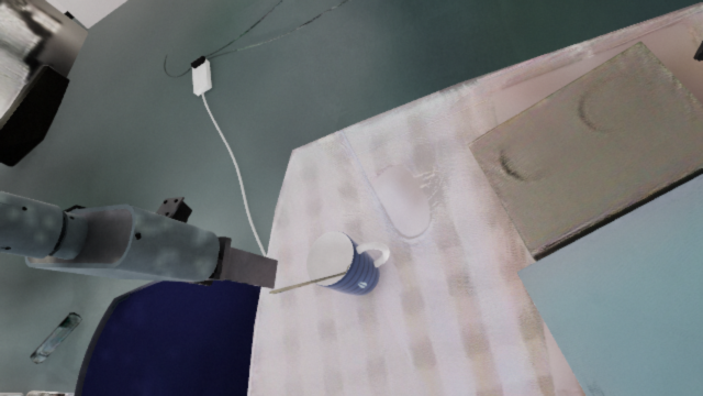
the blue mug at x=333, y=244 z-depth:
0.70 metres
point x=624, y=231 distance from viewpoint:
0.51 metres
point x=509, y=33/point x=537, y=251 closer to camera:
Point x=537, y=251
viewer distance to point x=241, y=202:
2.18 metres
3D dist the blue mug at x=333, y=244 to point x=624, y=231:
0.37 metres
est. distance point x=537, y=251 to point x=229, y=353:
0.69 metres
